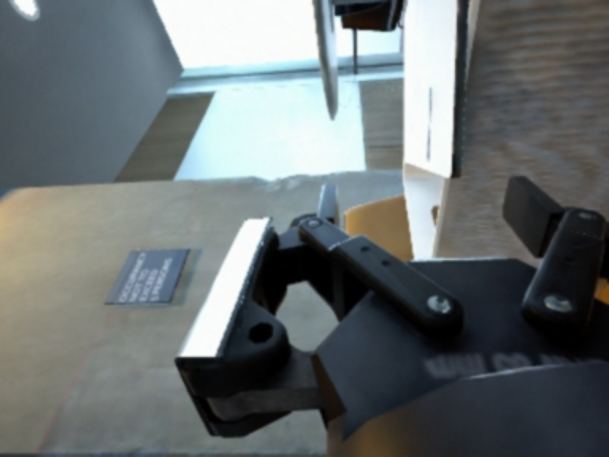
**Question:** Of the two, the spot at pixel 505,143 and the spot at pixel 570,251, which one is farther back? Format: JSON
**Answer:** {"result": "spot at pixel 505,143"}

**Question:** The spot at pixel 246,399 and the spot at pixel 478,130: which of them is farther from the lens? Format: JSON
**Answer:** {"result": "spot at pixel 478,130"}

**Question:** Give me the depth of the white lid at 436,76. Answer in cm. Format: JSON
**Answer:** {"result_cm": 22.2}

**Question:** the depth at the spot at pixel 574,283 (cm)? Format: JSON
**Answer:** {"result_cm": 6.7}

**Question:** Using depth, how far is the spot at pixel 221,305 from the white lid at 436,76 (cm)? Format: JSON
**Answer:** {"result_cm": 22.8}

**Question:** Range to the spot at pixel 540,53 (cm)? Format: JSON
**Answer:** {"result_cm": 17.0}

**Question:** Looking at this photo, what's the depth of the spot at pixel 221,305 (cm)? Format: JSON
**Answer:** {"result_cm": 7.8}

